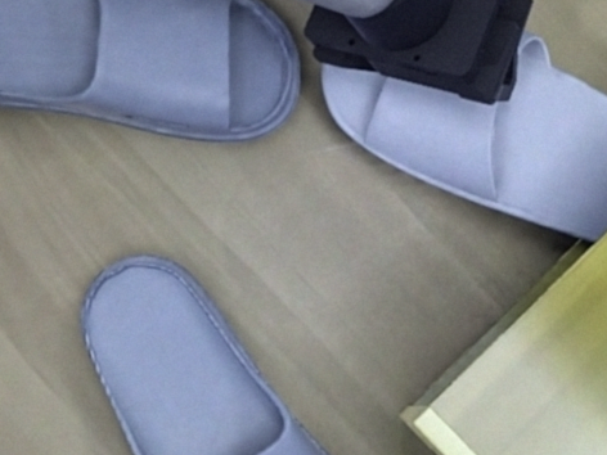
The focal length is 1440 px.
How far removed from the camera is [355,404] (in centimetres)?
93.6

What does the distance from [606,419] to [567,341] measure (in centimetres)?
4.2

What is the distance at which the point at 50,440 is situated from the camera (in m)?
0.942

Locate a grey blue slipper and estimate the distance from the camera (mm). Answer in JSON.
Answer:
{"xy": [32, 35], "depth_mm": 958}

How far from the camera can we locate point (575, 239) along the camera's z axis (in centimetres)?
94.2

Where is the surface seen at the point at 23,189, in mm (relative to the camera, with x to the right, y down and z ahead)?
(-184, -25, 962)

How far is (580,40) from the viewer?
95.8 centimetres

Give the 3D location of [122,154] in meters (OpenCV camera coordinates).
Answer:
(-0.120, -0.048, 0.962)

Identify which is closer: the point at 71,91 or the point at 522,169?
the point at 522,169

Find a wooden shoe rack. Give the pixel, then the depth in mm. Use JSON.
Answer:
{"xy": [574, 390], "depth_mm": 700}

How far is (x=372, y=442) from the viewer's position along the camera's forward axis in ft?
3.059

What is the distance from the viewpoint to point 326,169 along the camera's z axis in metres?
0.955

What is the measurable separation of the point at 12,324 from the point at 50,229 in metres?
0.066

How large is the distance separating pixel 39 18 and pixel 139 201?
0.454 feet

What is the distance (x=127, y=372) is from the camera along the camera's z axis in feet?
3.040

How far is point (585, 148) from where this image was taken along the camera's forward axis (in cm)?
86.1

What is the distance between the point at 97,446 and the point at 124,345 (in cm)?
6.9
